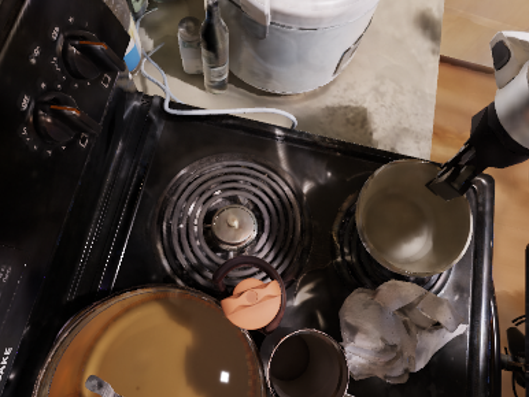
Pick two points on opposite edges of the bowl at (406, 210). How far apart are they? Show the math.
Real size ≈ 15.3 cm
Opposite edges: (371, 176), (457, 262)
Size in the image = √((457 - 371)² + (262 - 176)²) = 122 px
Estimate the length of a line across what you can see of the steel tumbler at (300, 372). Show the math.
Real size ≈ 7.9 cm
Opposite edges: (265, 381), (348, 361)
Size in the image = √((348 - 265)² + (381 - 361)²) = 85 px
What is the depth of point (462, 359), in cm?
61.6
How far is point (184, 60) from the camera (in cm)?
69.9
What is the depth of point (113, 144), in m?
0.603
